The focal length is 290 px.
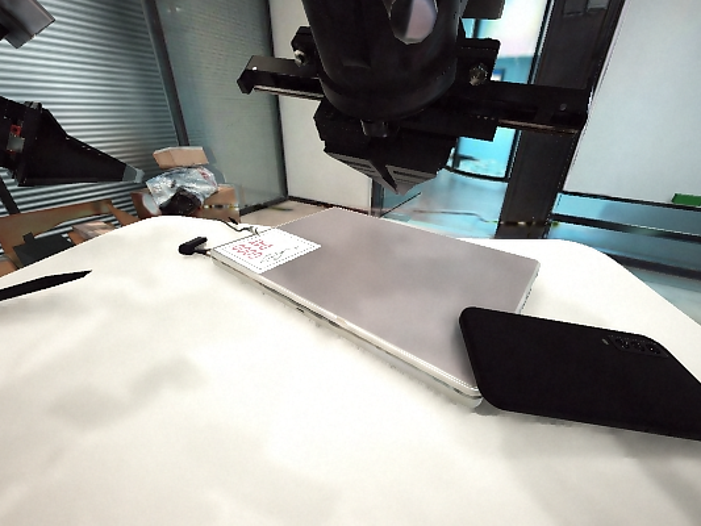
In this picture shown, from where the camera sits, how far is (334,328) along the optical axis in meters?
0.24

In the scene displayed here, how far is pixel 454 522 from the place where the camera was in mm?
137

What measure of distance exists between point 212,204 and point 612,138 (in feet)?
6.75

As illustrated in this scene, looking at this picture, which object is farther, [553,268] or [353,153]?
[553,268]

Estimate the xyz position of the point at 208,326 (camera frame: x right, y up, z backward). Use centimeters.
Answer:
(-12.5, -5.7, -26.5)

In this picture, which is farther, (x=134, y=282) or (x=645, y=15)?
(x=645, y=15)

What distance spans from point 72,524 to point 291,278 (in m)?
0.20

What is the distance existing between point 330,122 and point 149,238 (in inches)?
16.06

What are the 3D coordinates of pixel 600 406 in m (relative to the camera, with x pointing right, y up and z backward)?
(0.145, -0.084, -0.161)

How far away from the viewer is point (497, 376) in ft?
0.56

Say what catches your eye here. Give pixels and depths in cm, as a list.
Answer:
- black phone (516, 359): 18.3 cm
- laptop (410, 312): 24.5 cm

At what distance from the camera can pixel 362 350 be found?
0.24 meters

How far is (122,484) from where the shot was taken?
15.6 centimetres

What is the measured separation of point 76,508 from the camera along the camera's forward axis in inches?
5.80

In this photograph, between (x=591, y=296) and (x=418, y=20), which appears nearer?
(x=418, y=20)

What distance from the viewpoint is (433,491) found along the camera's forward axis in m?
0.15

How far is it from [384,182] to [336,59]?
0.09 metres

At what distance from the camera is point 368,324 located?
9.12 inches
